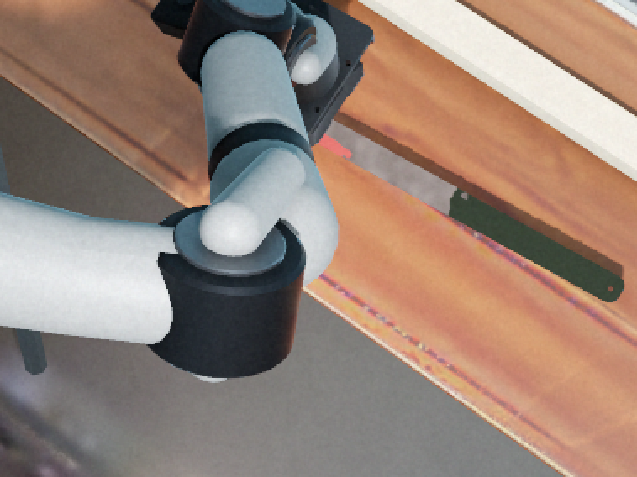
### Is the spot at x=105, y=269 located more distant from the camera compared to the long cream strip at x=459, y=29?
No.

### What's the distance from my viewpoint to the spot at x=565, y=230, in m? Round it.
Approx. 2.3 m.

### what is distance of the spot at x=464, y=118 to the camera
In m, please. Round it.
Approx. 2.3 m.

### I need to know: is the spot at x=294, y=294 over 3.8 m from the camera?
No.

